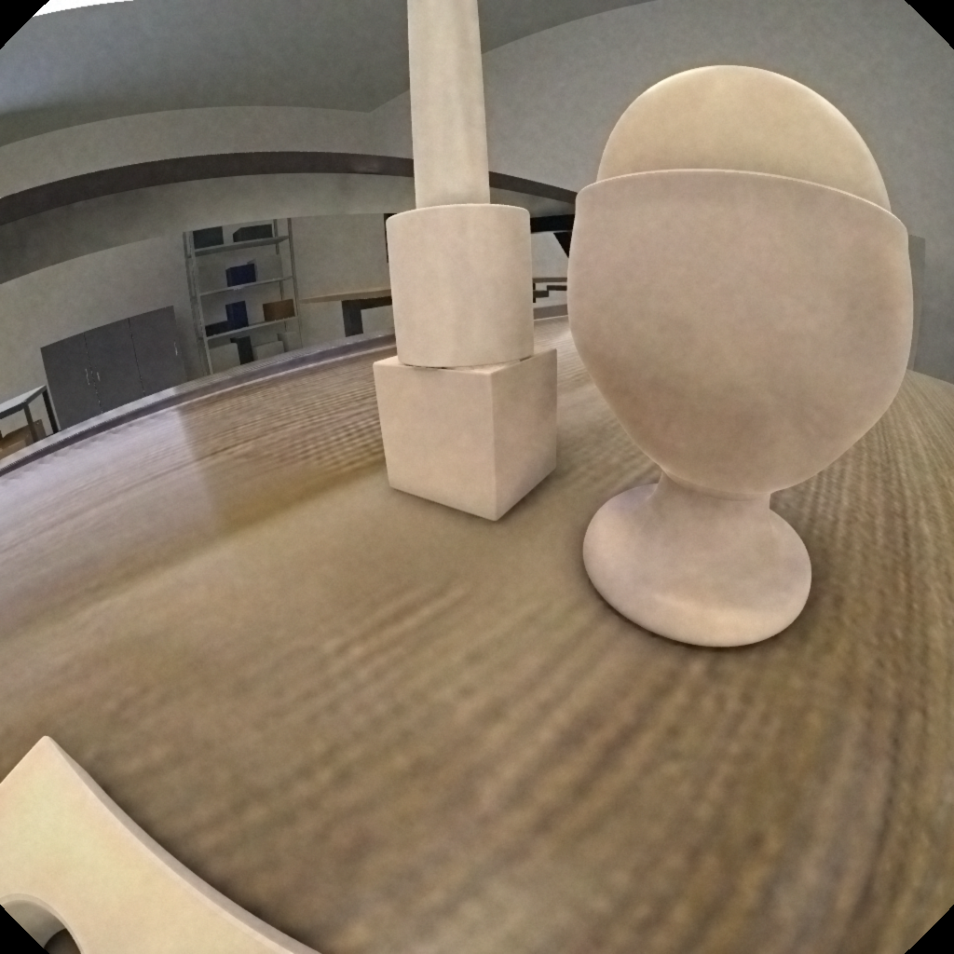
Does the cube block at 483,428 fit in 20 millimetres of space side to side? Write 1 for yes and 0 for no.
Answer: 0
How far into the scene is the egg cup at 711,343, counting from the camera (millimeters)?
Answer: 35 millimetres.
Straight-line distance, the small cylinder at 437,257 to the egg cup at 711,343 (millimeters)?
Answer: 51 millimetres.
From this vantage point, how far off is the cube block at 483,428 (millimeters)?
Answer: 79 millimetres.
